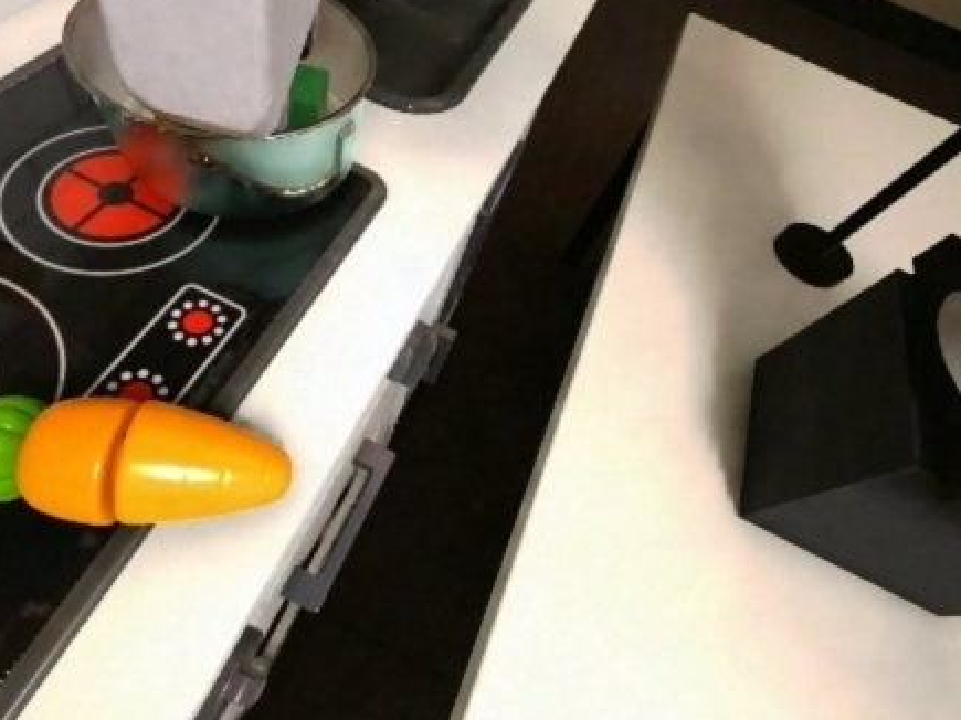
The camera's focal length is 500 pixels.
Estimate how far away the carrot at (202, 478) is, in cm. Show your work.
Physical size ≈ 3.1 cm
Endpoints: (202, 413), (202, 518)
Size in pixels = 518 - 413 = 105 px
Distance from the camera = focal length × physical size / size in pixels = 500 × 3.1 / 105 = 14.8 cm
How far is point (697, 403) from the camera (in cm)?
37.5
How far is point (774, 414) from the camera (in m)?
0.349
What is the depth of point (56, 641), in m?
0.145
